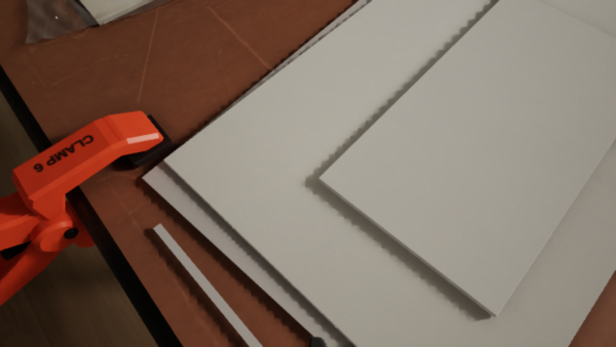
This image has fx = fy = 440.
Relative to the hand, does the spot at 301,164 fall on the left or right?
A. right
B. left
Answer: B.
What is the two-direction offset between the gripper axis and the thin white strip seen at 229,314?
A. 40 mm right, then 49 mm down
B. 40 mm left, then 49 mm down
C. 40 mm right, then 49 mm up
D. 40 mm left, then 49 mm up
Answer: B.
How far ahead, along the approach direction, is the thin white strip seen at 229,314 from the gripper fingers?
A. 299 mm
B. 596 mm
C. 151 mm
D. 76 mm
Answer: D.
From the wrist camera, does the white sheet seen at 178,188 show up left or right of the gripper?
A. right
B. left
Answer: B.
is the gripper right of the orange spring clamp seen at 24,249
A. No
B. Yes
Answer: B.
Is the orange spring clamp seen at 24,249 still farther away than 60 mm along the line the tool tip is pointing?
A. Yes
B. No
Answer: A.
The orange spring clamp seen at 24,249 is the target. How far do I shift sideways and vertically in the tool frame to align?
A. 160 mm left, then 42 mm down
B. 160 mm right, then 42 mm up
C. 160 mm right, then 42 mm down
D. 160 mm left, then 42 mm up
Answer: A.
